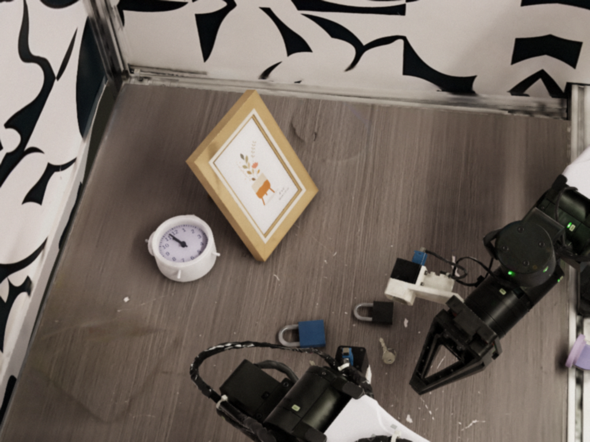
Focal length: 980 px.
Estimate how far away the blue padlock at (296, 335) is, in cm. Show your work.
Actual span ≈ 6.2 cm
Opposite edges: (278, 337), (324, 332)
Apparent span = √((324 − 278)² + (337 − 332)²) = 46 px
Distance from the camera = focal length × actual span ÷ apparent span = 980 × 6.2 ÷ 46 = 132.1 cm
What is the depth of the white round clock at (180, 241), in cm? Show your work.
Actual span ≈ 9.5 cm
Opposite edges: (168, 219), (201, 277)
Apparent span = √((201 − 168)² + (277 − 219)²) = 67 px
Distance from the camera = focal length × actual span ÷ apparent span = 980 × 9.5 ÷ 67 = 139.0 cm
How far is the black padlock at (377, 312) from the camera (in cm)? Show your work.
Actual span ≈ 5.3 cm
Opposite edges: (353, 311), (392, 313)
Apparent span = √((392 − 353)² + (313 − 311)²) = 39 px
Distance from the camera = focal length × actual span ÷ apparent span = 980 × 5.3 ÷ 39 = 133.2 cm
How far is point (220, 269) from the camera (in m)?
1.385
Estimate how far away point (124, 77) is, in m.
1.605
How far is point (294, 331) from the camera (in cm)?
132.3
